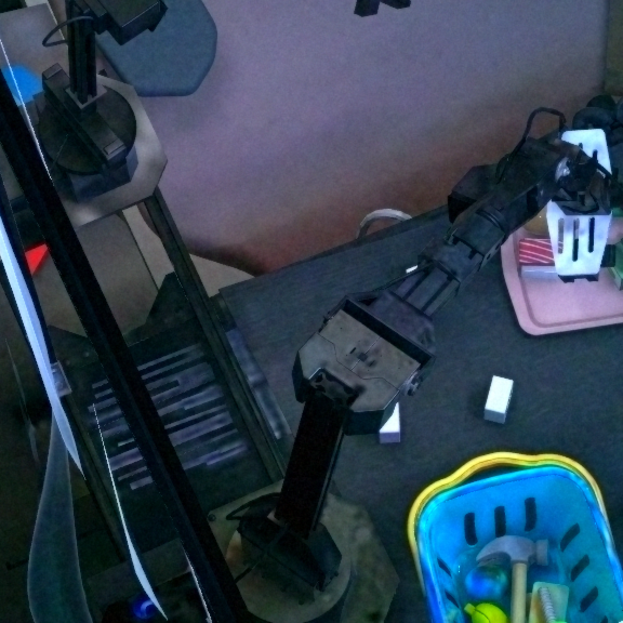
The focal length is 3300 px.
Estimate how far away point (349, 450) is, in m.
3.391
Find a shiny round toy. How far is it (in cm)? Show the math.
Position in the image: (493, 582)
Edges: (464, 584), (511, 584)
Size in the image = 511 - 464 = 47 px
Actual size ~ 4.7 cm
Depth = focal length * actual size / size in the image = 3300 * 4.7 / 47 = 330.0 cm
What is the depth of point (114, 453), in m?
3.406
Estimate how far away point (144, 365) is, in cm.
343.5
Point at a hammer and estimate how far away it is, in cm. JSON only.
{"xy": [512, 553], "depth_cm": 331.1}
